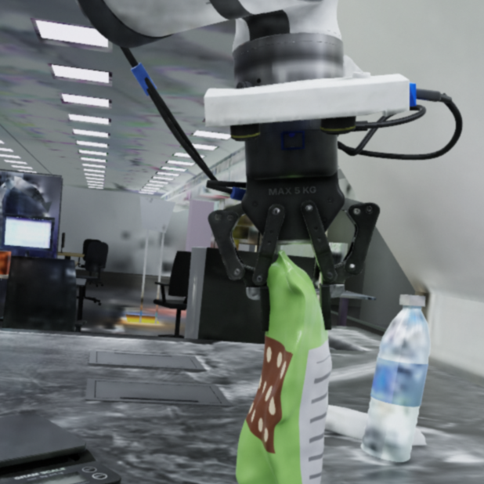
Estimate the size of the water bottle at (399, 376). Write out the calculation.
True size ≈ 19.8 cm
Endpoints: (384, 460), (412, 305)
Size in pixels = √((412 - 384)² + (460 - 305)²) = 158 px
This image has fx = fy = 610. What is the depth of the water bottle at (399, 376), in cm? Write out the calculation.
Distance = focal length · true size / size in pixels = 610 · 19.8 / 158 = 76.4 cm
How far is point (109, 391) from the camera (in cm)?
97.1
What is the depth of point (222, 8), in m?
0.410
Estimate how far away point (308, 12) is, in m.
0.447
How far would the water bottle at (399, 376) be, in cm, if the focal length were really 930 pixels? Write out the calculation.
Distance = focal length · true size / size in pixels = 930 · 19.8 / 158 = 116.5 cm
